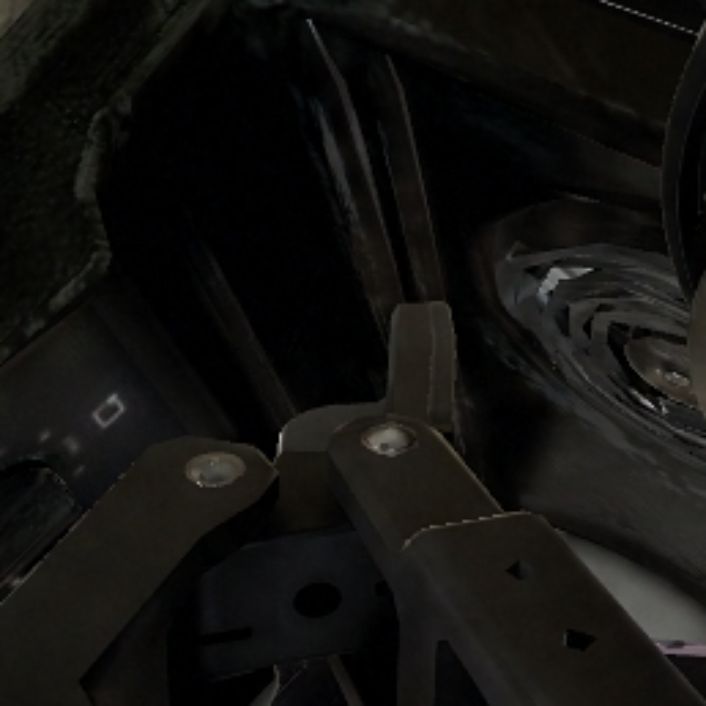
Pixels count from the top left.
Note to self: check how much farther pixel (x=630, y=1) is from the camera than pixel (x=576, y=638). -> 34.7 cm.
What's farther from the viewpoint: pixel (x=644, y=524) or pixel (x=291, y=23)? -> Pixel (x=644, y=524).
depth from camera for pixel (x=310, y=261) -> 65.4 cm.
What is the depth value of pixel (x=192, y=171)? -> 52.0 cm.
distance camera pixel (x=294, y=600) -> 11.8 cm.
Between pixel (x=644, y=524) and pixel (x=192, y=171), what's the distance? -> 41.6 cm.
